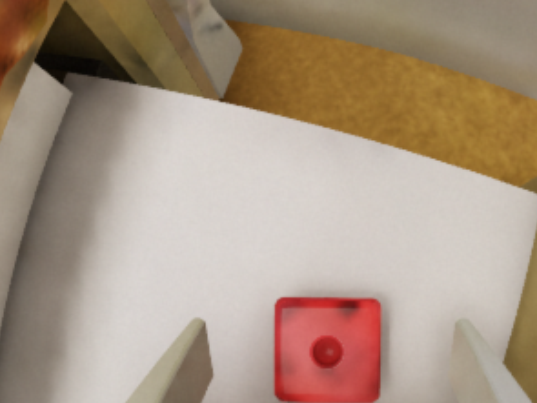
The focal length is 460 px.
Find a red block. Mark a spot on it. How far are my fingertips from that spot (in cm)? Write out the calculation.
Where the fingertips would meet: pixel (330, 347), depth: about 11.8 cm
Red block: pixel (314, 361), depth: about 14.6 cm
Forward = object depth - fingertip depth = 14.6 - 11.8 = 2.8 cm
Right of the fingertips: about -0.6 cm
Down from the fingertips: about 1.0 cm
Straight-line distance = sqrt(forward^2 + right^2 + down^2) = sqrt(2.8^2 + (-0.6)^2 + 1.0^2) = 3.0 cm
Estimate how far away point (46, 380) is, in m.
0.179
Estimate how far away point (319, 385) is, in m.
0.145
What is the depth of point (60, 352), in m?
0.180
